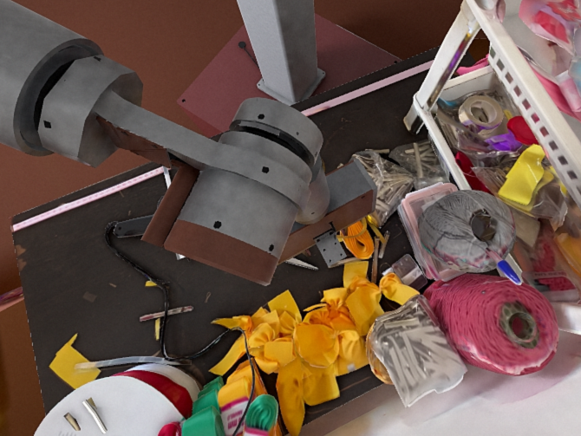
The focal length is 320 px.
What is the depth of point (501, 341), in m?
0.351
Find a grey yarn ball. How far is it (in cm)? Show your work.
Location: (498, 235)
Edge pixels: (448, 266), (485, 192)
Span in pixels = sqrt((485 - 448)^2 + (266 - 192)^2) = 83 px
True span: about 10.1 cm
Distance = focal length * true span / span in pixels = 320 * 10.1 / 83 = 38.9 cm
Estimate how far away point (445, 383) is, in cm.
38.9
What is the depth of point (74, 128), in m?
0.160
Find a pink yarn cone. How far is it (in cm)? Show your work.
Location: (498, 330)
Edge pixels: (482, 368), (497, 276)
Span in pixels = sqrt((497 - 482)^2 + (368 - 276)^2) = 93 px
True span: about 10.6 cm
Distance = focal length * true span / span in pixels = 320 * 10.6 / 93 = 36.5 cm
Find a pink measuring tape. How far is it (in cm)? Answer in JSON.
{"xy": [153, 172], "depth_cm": 56.8}
